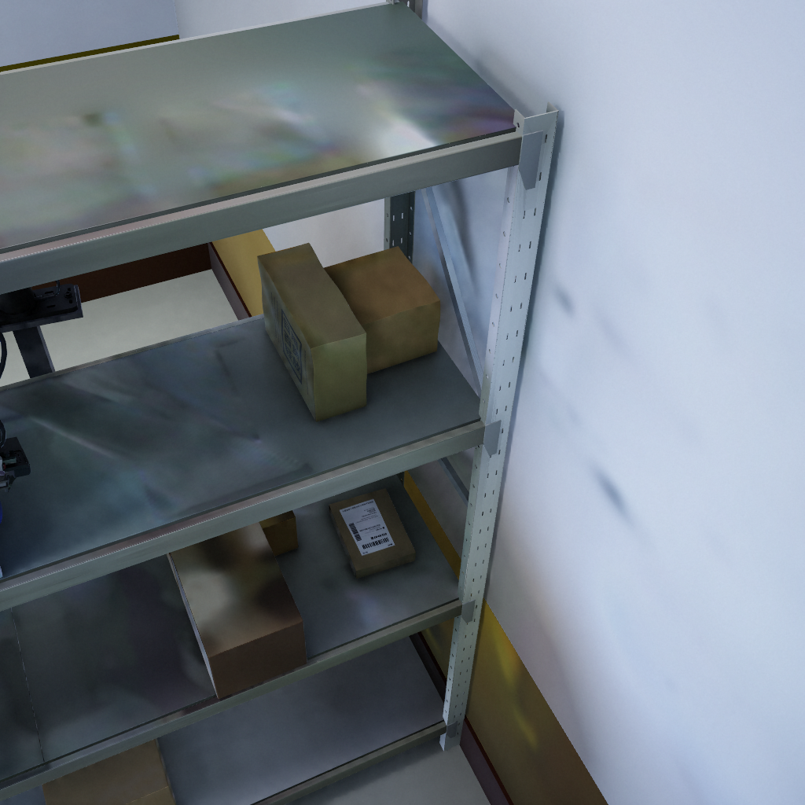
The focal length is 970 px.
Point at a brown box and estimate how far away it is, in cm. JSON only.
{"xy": [245, 624], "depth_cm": 174.7}
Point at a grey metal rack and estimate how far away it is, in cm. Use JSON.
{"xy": [386, 79], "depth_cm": 127.0}
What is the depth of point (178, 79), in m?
1.259
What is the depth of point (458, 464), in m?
1.918
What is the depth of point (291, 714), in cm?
238.9
